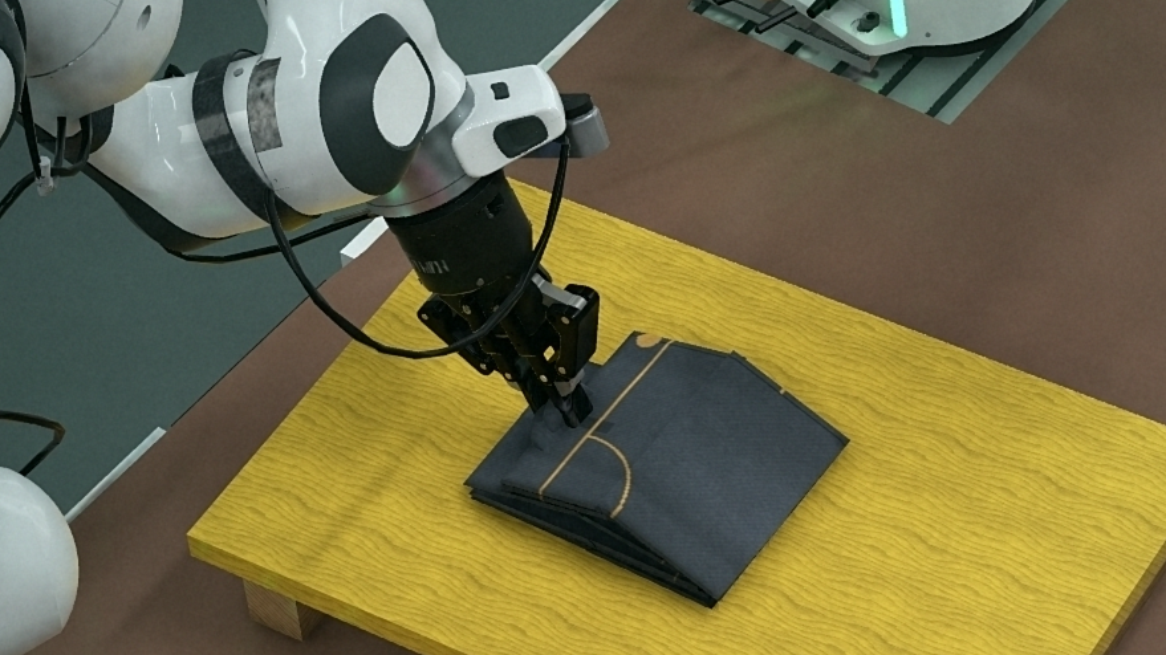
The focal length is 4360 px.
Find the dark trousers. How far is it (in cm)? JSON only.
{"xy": [712, 454], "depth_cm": 265.4}
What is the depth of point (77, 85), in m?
2.26
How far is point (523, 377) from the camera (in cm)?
267.4
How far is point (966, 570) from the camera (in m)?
2.63
